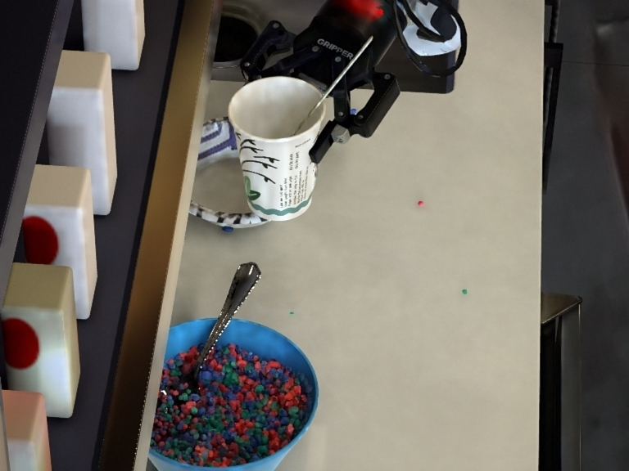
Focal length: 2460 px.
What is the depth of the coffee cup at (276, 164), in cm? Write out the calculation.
True size ≈ 13.3 cm
Edge pixels: (276, 76), (276, 220)
Size in the image = 220 - 76 = 144 px
Depth = focal length * true size / size in the image = 2460 * 13.3 / 144 = 227.2 cm
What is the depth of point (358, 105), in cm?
248.5
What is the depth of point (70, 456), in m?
1.319
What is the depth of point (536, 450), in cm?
216.0
